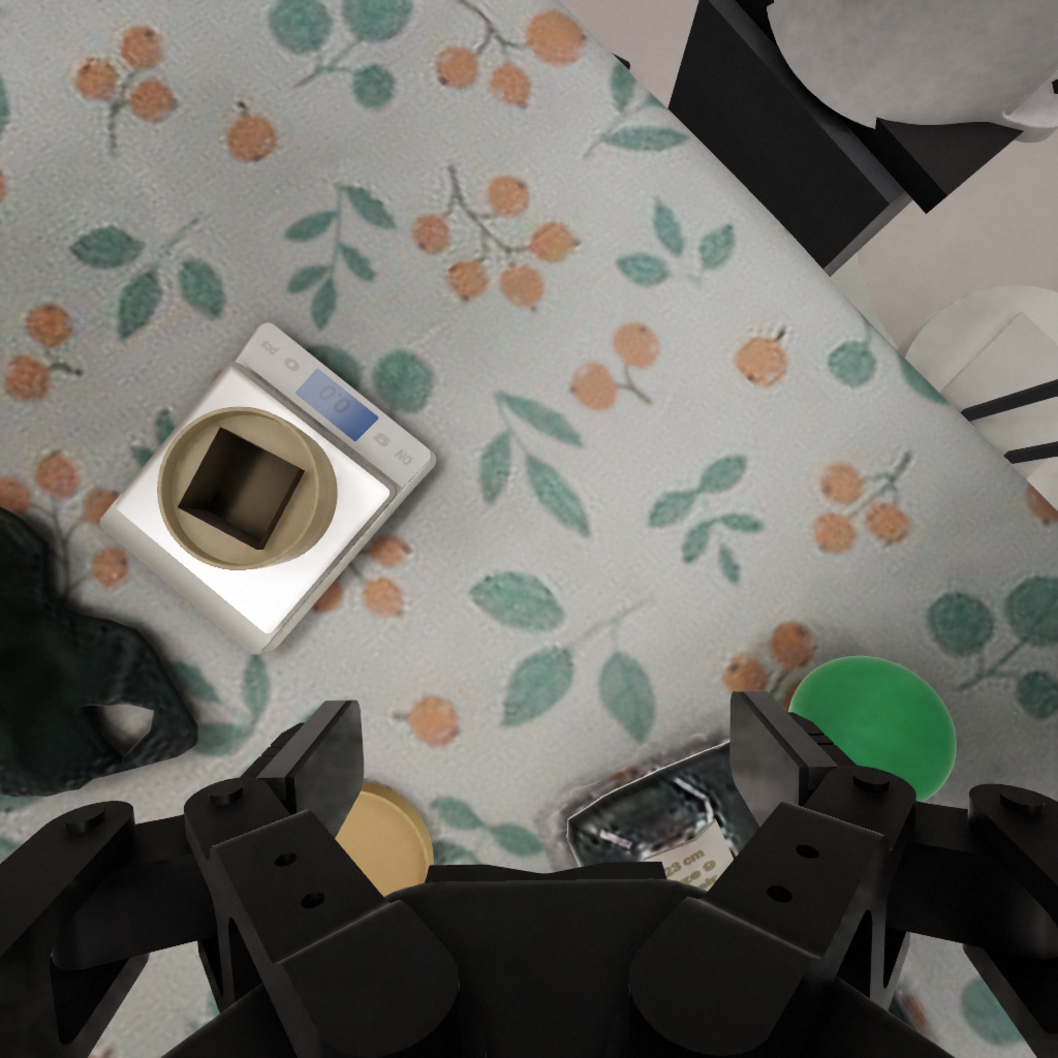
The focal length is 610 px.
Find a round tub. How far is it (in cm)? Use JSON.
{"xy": [248, 479], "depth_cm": 27.4}
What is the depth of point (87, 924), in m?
0.087
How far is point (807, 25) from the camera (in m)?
0.272
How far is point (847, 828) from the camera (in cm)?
7.5
